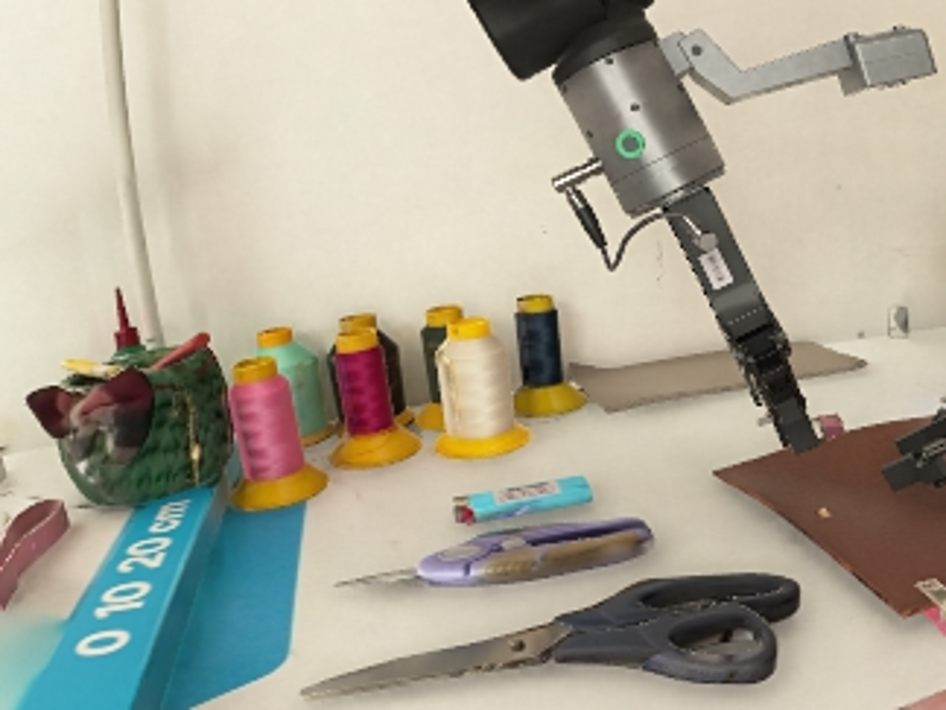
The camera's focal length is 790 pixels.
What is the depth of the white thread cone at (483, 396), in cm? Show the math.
Actual span ≈ 9.6 cm
Opposite edges: (483, 319), (483, 458)
Span in the image = 458 − 319 = 139 px
Depth = focal length × actual span ÷ span in the image = 790 × 9.6 ÷ 139 = 54.6 cm
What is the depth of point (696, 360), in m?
0.718
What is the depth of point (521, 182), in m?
0.644
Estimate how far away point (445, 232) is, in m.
0.639
